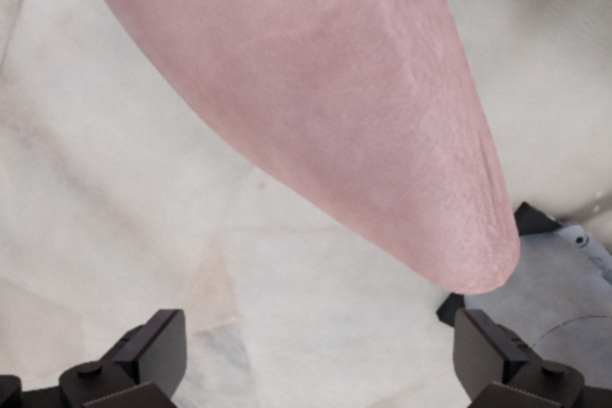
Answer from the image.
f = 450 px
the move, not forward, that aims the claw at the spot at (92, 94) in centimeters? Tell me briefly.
Jog 23.6 centimeters left and 11.0 centimeters up.
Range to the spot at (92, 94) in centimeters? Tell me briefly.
Its depth is about 47.4 centimeters.
